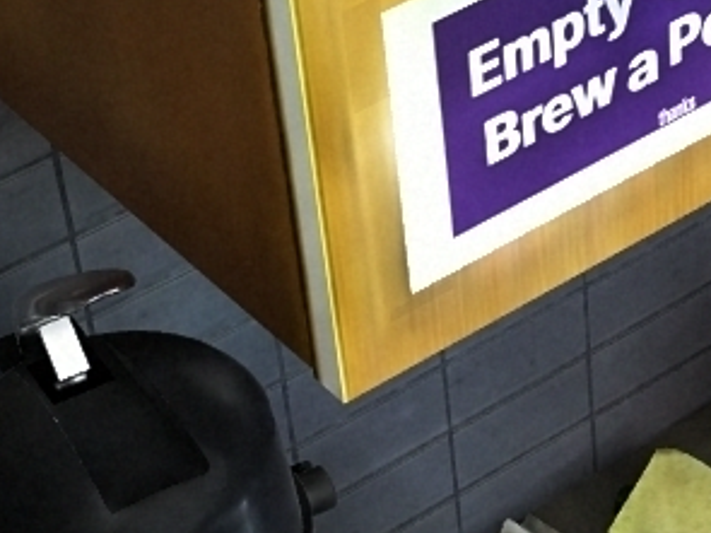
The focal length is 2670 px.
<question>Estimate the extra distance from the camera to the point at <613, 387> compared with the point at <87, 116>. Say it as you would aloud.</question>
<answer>Fifty-two centimetres</answer>
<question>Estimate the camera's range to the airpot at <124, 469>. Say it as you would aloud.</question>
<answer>One hundred three centimetres</answer>
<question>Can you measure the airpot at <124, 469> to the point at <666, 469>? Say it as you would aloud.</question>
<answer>Fifty-six centimetres</answer>
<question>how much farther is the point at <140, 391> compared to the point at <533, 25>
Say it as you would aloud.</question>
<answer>Seventeen centimetres</answer>
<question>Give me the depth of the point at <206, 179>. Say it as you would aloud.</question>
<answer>Ninety-four centimetres</answer>
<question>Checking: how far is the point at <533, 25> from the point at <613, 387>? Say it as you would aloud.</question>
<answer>Sixty-seven centimetres</answer>
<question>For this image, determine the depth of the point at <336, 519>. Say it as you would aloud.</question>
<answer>One hundred forty-four centimetres</answer>
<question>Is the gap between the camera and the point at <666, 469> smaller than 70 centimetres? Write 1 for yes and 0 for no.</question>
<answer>0</answer>
